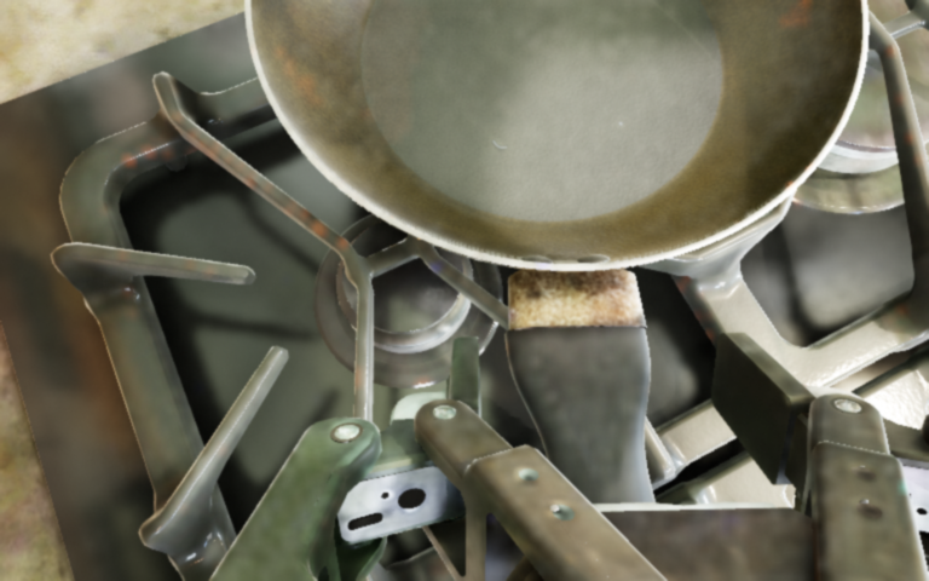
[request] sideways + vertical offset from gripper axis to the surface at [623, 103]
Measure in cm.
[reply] 2.3 centimetres to the right, 6.4 centimetres up
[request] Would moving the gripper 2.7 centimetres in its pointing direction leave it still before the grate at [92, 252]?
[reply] Yes
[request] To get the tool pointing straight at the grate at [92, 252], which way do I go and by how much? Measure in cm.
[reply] 16.8 centimetres to the left, 1.6 centimetres up
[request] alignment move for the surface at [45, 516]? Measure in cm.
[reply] 20.6 centimetres to the left, 9.3 centimetres down
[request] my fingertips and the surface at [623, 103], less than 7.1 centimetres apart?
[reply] No
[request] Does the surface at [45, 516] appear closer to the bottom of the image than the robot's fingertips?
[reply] Yes
